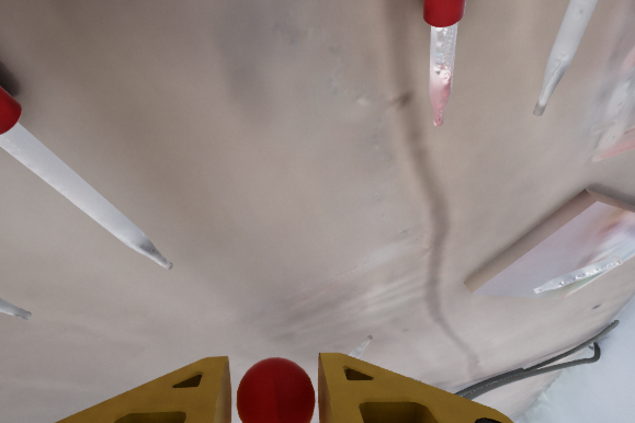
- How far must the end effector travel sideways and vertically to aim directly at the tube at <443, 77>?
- Right by 5.1 cm / up by 4.8 cm.
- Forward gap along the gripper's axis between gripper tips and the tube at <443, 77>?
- Approximately 6.4 cm.
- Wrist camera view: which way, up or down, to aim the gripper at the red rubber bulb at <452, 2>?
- Up.
